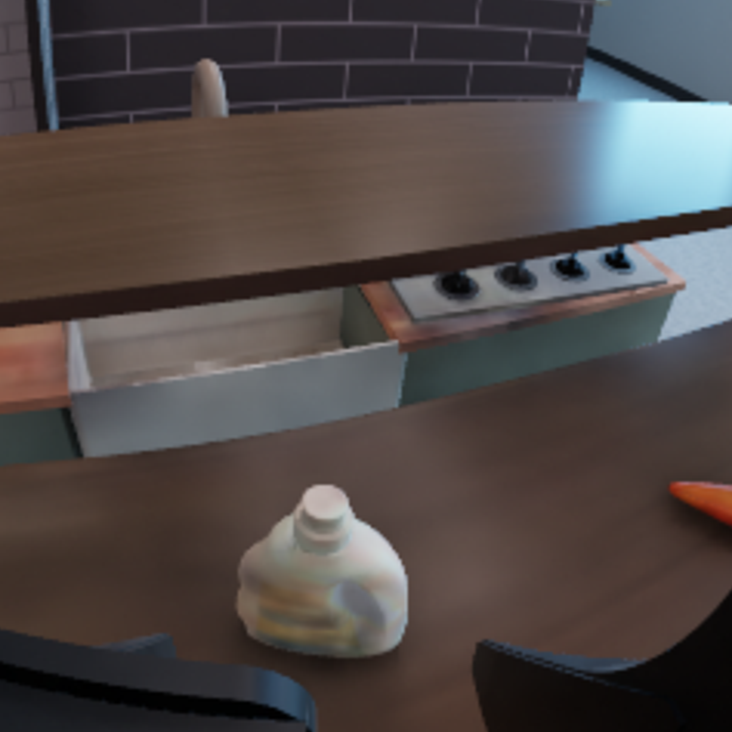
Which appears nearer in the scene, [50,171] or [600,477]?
[50,171]

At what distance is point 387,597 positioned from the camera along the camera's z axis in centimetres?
21.2

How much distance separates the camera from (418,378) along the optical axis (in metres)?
0.577

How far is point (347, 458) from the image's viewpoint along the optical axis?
0.330 meters

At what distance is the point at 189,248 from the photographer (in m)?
0.252

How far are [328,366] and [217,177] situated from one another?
23.6 cm

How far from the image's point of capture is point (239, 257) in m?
0.250

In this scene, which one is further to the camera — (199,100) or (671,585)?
(199,100)

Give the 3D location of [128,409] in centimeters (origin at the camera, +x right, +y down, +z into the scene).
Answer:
(-18.2, 3.8, 47.3)

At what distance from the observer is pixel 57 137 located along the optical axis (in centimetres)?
33.6

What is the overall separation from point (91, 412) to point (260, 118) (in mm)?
257

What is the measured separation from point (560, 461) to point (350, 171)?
0.193 meters

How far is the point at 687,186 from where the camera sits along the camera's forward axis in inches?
13.53

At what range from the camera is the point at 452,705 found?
232 millimetres

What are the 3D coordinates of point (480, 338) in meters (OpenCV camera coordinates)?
(0.103, -0.024, 0.574)

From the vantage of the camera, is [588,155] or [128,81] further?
[128,81]

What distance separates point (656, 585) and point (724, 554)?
1.85 inches

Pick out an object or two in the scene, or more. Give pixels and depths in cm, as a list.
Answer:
- white bottle (307, 591): 20.6 cm
